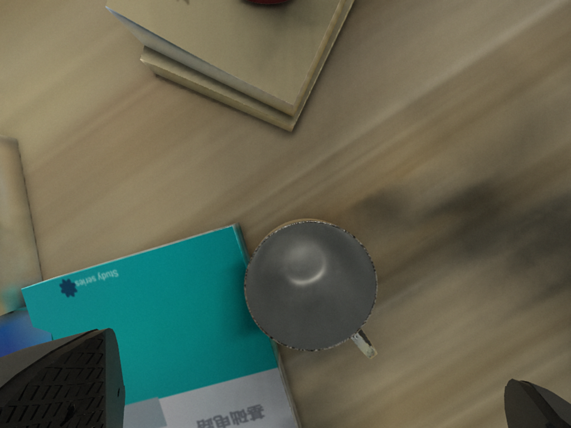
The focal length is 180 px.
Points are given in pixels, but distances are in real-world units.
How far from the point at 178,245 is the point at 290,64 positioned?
155 millimetres

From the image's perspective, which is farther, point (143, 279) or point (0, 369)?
point (143, 279)

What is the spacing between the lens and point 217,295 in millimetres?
150

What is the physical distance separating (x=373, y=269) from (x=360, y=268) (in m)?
0.021

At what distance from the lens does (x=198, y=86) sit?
147 millimetres

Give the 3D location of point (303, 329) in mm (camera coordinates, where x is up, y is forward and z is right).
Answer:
(-81, 129, 12)

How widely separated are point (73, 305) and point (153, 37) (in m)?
0.212

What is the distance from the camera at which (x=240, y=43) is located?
0.122m

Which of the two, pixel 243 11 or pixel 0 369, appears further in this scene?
pixel 243 11

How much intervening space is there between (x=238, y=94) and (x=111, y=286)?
18.4cm

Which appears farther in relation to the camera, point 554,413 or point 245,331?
point 245,331

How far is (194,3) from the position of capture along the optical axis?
0.386ft

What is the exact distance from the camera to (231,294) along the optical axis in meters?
0.150

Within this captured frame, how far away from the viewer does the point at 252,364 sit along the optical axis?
0.507 feet

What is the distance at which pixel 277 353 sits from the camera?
6.55 inches

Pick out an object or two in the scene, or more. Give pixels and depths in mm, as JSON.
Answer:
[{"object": "cream notebook", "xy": [170, 69], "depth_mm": 142}, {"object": "shiny metal container", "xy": [306, 280], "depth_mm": 164}]

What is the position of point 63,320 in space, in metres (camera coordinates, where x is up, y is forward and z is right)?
(-0.087, 0.150, -0.182)

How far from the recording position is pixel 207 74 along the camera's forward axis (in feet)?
0.461
